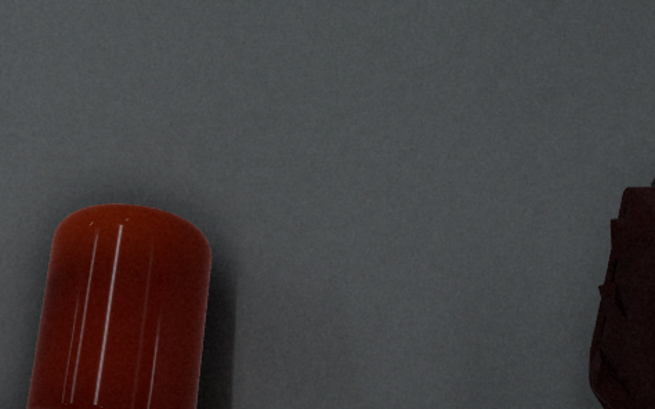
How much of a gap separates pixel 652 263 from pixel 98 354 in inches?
2.11

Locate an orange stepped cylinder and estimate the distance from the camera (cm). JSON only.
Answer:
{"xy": [126, 282], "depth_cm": 10.0}

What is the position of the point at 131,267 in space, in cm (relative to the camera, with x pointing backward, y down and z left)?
(-10.0, 0.6, 2.0)

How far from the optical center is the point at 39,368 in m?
0.100

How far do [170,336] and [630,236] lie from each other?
0.158 feet

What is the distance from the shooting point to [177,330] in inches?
3.98

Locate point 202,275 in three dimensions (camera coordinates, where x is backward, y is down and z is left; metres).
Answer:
(-0.106, 0.008, 0.013)

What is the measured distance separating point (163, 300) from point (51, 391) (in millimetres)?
14

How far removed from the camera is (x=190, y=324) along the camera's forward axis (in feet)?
0.338

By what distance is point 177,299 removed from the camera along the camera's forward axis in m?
0.102

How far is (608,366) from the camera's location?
7.5 centimetres

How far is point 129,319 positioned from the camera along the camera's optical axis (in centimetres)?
9.8

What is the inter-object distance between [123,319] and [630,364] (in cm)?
4.9

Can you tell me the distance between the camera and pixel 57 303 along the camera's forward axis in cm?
10.1

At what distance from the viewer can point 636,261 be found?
0.071 m
